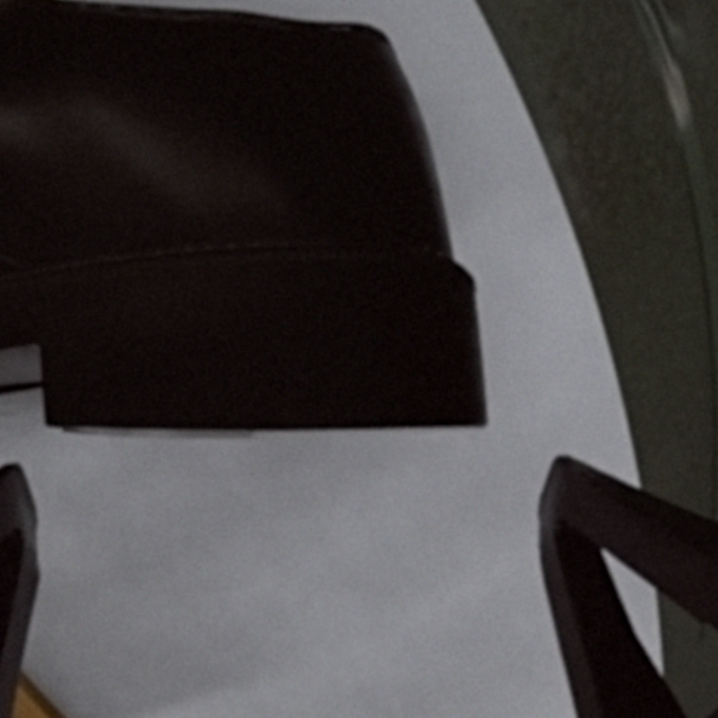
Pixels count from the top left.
Where along the depth axis is the black leather shoe @ column 11, row 217, counting from the camera (mm)? Answer in JSON.
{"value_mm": 80}

Estimate the distance from the camera to pixel column 221, row 710. In mm, please. Answer in JSON.
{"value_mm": 227}

Seen from the camera, which is farther off, pixel column 422, row 261 or pixel column 300, row 500? Answer in JSON.
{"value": "pixel column 300, row 500"}

what is distance of pixel column 295, row 96 to the camera
In mm, please. Answer in JSON.
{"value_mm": 93}

In three-dimensional space, how far apart are pixel column 682, row 517 and the black leather shoe @ column 11, row 217 (mm)? Answer in JSON.
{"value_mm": 114}

